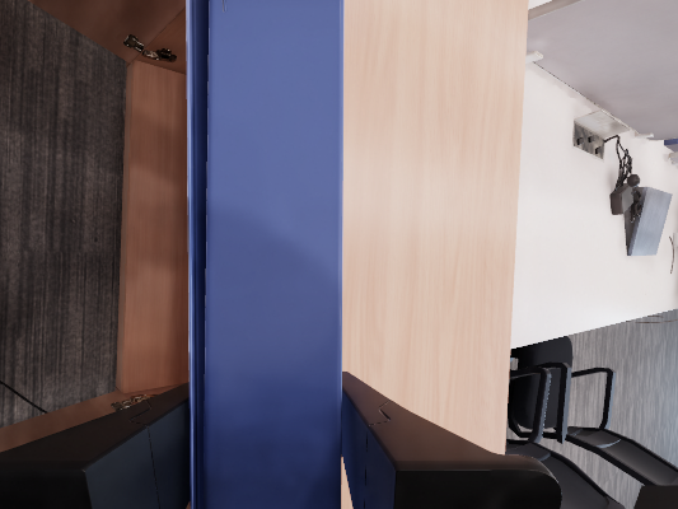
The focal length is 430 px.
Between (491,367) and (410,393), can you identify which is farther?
(491,367)

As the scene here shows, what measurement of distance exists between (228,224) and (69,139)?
1.165m

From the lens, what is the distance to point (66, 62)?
1.029 m

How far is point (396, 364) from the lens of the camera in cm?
54.1

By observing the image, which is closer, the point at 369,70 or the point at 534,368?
the point at 369,70

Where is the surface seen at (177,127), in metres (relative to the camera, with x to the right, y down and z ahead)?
(-0.439, -0.343, 1.148)

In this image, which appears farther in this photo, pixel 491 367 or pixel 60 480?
pixel 491 367

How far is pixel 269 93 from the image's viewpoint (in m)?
0.108

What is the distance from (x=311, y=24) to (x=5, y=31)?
121.3cm

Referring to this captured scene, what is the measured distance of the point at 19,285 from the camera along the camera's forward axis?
3.227 feet

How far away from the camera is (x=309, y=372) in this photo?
0.355 ft

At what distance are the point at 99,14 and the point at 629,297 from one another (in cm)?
188.2

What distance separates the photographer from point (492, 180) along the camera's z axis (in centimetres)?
67.7

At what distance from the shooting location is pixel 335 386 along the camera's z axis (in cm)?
10.8

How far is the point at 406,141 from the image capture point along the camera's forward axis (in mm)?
536

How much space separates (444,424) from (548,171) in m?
0.806

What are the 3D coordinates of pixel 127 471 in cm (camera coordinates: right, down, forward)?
(-4.2, 4.3, 8.3)
